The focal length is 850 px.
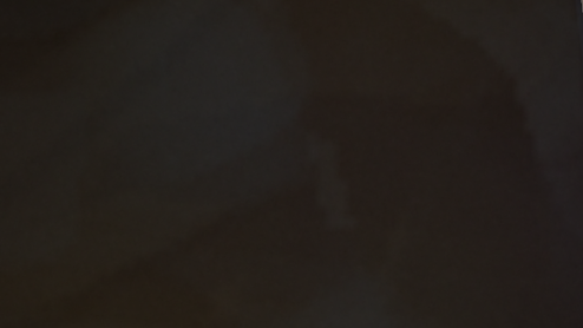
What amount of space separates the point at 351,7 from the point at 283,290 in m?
0.027

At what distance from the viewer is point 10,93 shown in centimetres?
7.4

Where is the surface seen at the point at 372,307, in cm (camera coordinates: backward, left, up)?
(-6.7, -0.6, -1.1)

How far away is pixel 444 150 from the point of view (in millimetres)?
72

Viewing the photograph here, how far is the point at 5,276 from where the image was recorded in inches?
2.65

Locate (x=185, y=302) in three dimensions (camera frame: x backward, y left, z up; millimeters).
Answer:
(-67, 8, -11)

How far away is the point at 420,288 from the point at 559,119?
1.9cm

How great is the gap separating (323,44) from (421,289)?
2.3 centimetres

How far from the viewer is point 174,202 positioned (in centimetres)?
7.0

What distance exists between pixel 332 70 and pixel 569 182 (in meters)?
0.022

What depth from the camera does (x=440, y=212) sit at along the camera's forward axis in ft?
0.229

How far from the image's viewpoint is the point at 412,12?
0.078 m

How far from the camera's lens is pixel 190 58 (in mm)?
75

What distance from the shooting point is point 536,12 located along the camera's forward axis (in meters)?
0.078

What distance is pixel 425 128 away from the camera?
0.073m

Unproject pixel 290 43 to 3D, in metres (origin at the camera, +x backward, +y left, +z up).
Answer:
(-0.076, 0.000, 0.011)
